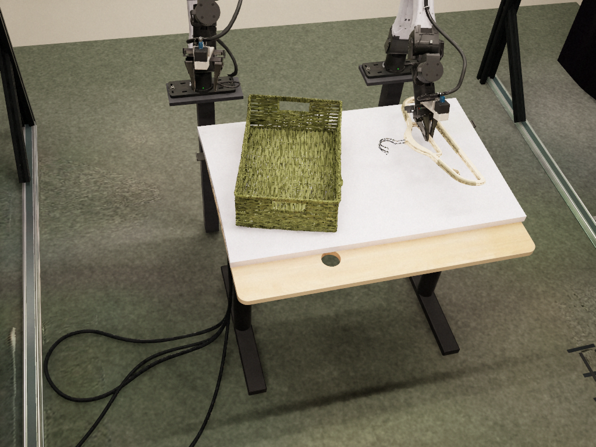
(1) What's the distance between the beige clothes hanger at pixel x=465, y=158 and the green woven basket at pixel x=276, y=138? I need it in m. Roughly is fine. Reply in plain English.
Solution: About 0.5 m.
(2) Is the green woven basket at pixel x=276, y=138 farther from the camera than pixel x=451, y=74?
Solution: No
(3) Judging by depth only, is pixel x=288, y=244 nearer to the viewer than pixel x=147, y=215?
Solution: Yes
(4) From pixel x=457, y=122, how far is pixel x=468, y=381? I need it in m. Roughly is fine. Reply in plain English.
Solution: Best guess: 0.8 m.
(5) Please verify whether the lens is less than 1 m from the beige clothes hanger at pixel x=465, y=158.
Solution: No
